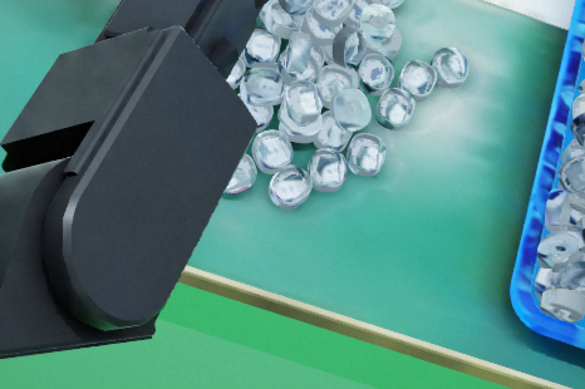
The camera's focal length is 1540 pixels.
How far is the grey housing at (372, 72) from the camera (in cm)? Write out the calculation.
Physical size ~ 2.7 cm
Opposite edges: (359, 66), (391, 82)
Size in the image = sqrt((391 - 359)**2 + (82 - 66)**2) = 36 px
Distance = focal length * physical size / size in the image = 1540 * 2.7 / 36 = 115.5 cm
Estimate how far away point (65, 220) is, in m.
0.735
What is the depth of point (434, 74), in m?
1.171
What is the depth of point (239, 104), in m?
0.849
